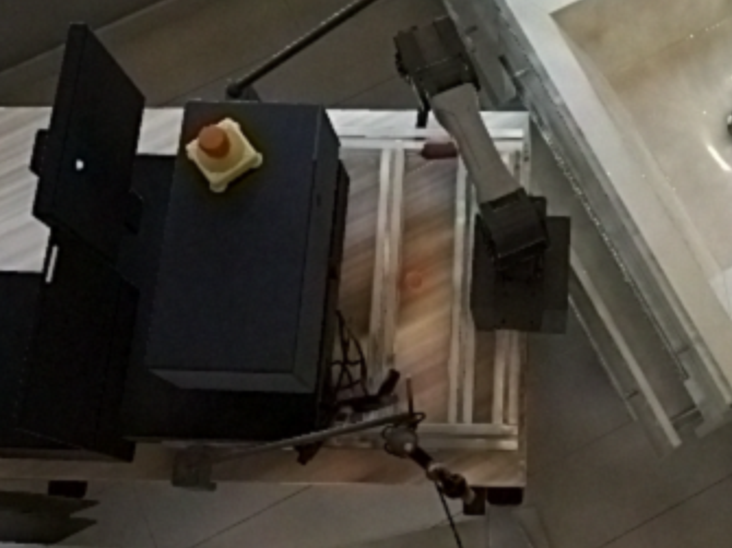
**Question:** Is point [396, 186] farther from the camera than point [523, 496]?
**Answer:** No

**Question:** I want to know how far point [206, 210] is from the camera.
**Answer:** 1.56 m

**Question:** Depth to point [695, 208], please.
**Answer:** 1.66 m

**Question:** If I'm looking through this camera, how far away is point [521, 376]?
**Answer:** 1.68 m

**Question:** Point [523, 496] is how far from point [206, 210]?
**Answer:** 1.04 m

